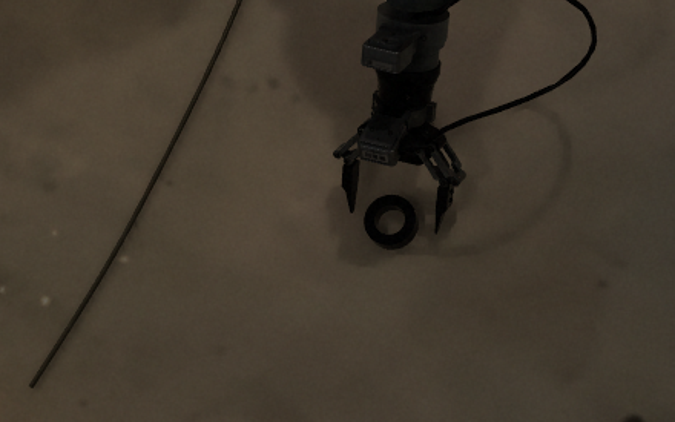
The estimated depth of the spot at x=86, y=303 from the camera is 2.01 m.
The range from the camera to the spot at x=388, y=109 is 1.85 m.
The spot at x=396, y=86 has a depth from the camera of 1.82 m.
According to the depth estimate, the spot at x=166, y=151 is 2.04 m from the camera.
